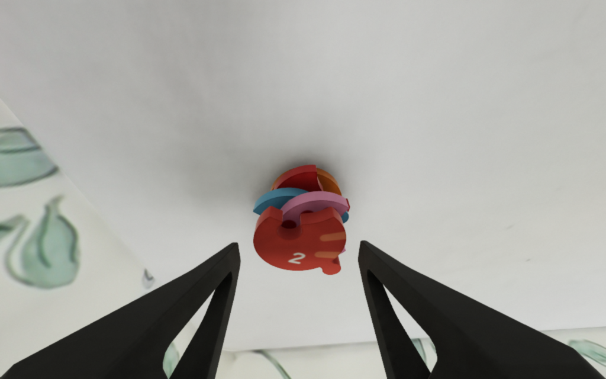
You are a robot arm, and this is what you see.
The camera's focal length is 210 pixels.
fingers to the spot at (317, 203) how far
28 mm.
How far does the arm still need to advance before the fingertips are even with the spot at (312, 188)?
23 mm.
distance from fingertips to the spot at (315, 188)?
36 mm.
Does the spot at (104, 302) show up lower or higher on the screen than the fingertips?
Lower.
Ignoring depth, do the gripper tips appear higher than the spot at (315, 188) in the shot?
No.
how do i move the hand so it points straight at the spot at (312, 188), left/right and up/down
Right 8 mm; up 26 mm.
